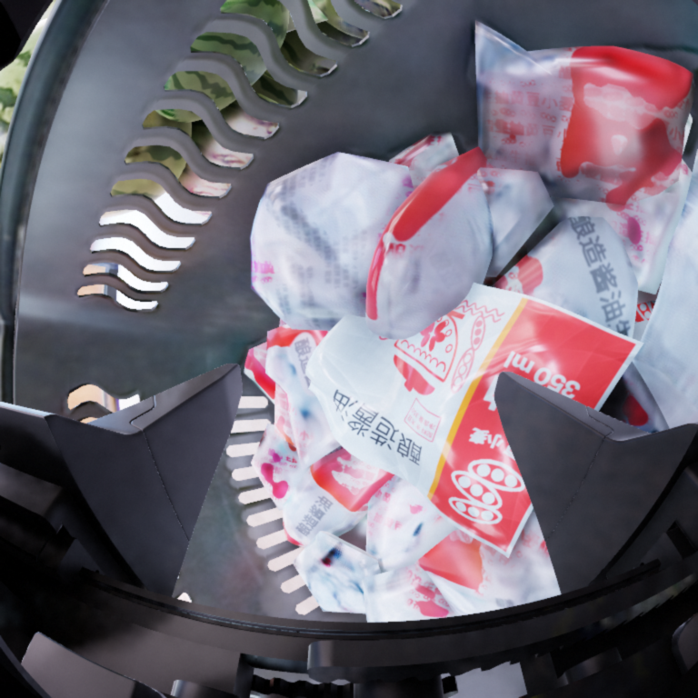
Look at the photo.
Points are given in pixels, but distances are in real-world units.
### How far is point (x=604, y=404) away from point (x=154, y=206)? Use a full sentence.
Between point (x=604, y=404) and point (x=154, y=206), the distance is 261 mm.

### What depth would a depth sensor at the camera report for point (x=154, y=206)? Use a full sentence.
The camera sees point (x=154, y=206) at a depth of 157 mm.

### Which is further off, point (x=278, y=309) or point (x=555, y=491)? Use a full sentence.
From the camera's viewpoint, the farther of point (x=278, y=309) and point (x=555, y=491) is point (x=278, y=309).

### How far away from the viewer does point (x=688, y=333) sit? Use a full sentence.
Point (x=688, y=333) has a depth from the camera of 86 mm.

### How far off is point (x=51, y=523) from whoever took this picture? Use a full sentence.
The photo places point (x=51, y=523) at a depth of 35 mm.

